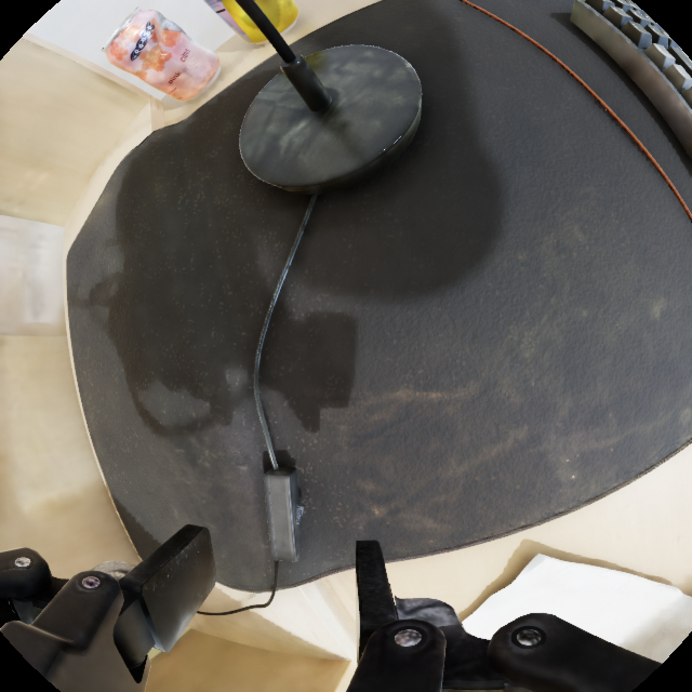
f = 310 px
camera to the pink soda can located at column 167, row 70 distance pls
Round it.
Roughly 0.17 m.

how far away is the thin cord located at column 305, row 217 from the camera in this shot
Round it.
That's 0.17 m.

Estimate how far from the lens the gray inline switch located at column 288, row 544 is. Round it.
Maybe 0.14 m.

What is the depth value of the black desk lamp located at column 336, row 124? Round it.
Approximately 0.14 m.

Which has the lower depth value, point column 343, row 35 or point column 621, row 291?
Point column 621, row 291 is in front.

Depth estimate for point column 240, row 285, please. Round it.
Somewhere near 0.19 m.

